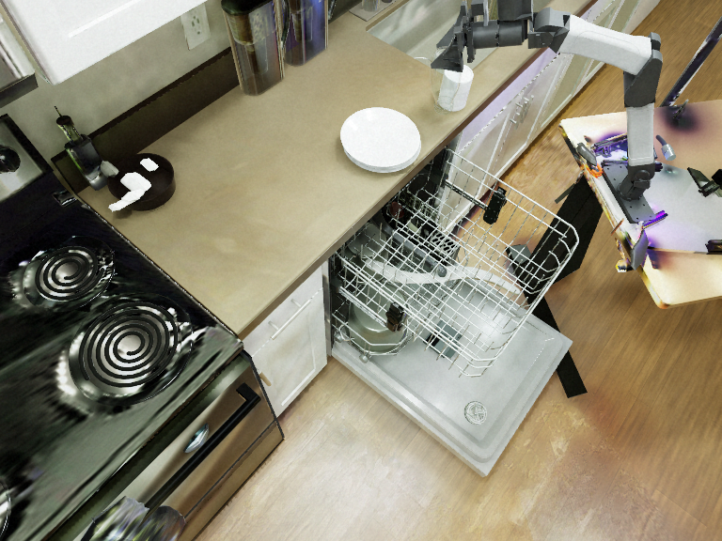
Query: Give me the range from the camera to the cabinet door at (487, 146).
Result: around 6.1 feet
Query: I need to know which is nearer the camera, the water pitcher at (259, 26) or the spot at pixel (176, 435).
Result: the spot at pixel (176, 435)
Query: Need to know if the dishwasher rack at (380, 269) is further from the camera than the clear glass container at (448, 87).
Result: yes
